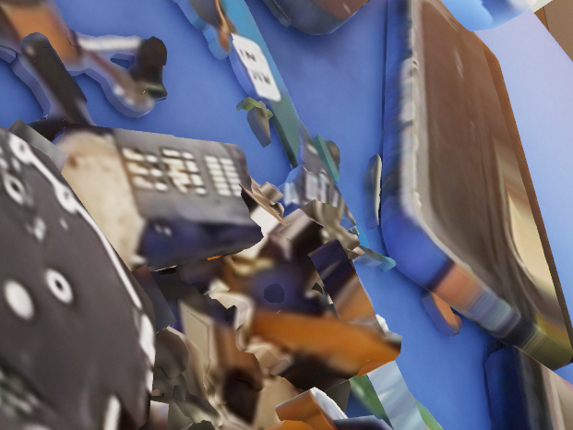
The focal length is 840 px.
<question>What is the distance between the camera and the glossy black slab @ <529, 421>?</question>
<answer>Approximately 7.2 in.</answer>
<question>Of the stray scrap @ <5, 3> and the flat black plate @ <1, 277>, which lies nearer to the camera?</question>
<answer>Pretty sure it's the flat black plate.</answer>
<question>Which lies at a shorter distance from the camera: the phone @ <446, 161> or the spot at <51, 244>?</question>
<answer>the spot at <51, 244></answer>
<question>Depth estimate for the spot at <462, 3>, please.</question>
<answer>I'd estimate 6.0 in.</answer>
